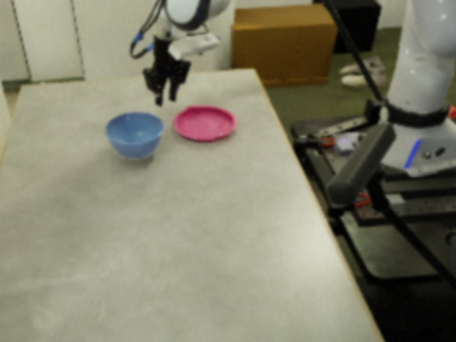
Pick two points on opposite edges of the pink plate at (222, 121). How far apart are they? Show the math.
Physical span ~ 17.8 cm
Opposite edges: (172, 123), (237, 123)
Apparent span = 237 - 172 = 65 px
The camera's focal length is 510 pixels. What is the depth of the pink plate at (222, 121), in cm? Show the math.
Depth = focal length * physical span / apparent span = 510 * 17.8 / 65 = 139.7 cm
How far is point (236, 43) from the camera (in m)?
2.904
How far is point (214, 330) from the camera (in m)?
0.893
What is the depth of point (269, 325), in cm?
89.7
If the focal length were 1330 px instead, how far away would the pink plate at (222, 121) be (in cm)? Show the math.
Depth = focal length * physical span / apparent span = 1330 * 17.8 / 65 = 364.2 cm
